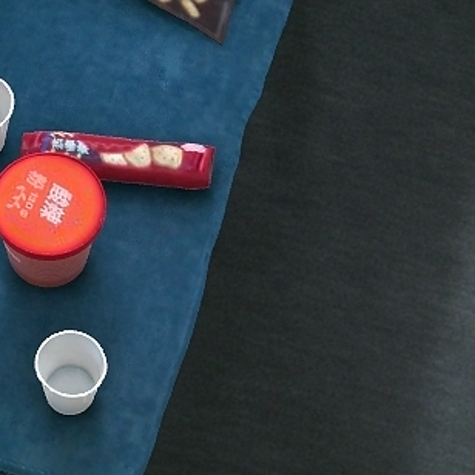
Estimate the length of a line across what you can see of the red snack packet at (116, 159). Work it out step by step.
Actual size ~ 20.9 cm
Endpoints: (20, 151), (212, 168)
Size in the image = sqrt((212 - 20)**2 + (168 - 151)**2) = 193 px
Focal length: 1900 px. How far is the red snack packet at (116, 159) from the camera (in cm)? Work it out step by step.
Distance from the camera = focal length * actual size / size in the image = 1900 * 20.9 / 193 = 205.8 cm
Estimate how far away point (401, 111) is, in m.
3.01
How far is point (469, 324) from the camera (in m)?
2.88
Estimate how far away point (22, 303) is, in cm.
202.5
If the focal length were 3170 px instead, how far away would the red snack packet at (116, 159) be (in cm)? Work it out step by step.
Distance from the camera = focal length * actual size / size in the image = 3170 * 20.9 / 193 = 343.3 cm
